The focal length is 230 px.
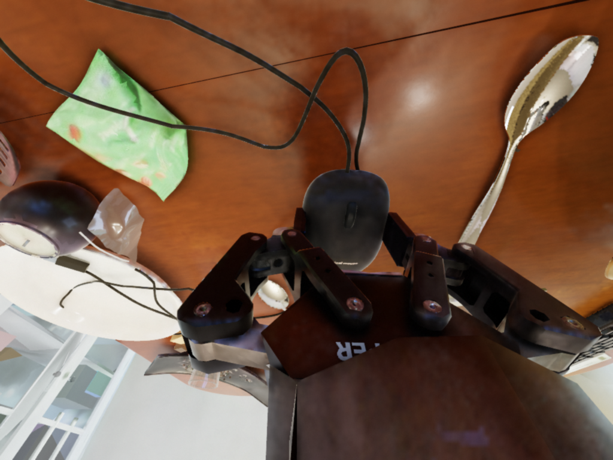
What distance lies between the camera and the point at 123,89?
6.42 inches

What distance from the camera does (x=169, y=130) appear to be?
18.2 centimetres

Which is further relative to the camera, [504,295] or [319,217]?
[319,217]

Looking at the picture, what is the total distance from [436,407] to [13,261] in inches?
16.70

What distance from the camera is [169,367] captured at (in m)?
0.48

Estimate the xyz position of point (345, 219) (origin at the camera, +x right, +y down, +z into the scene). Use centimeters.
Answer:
(2.5, -0.7, 14.8)

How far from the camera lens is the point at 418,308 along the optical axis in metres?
0.07

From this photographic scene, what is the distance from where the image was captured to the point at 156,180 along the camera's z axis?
0.21m

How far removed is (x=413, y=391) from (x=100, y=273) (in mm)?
394

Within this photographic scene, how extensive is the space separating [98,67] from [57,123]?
59mm

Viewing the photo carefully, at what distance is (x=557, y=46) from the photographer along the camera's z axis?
0.462 feet

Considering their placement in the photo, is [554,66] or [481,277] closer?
[481,277]

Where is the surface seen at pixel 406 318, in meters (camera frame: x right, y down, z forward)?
(0.034, 0.030, 0.078)

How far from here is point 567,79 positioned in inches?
6.21

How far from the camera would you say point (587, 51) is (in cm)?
14.3

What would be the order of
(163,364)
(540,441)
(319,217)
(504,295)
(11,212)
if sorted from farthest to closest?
(163,364), (11,212), (319,217), (504,295), (540,441)

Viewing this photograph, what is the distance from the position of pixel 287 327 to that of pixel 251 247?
47 millimetres
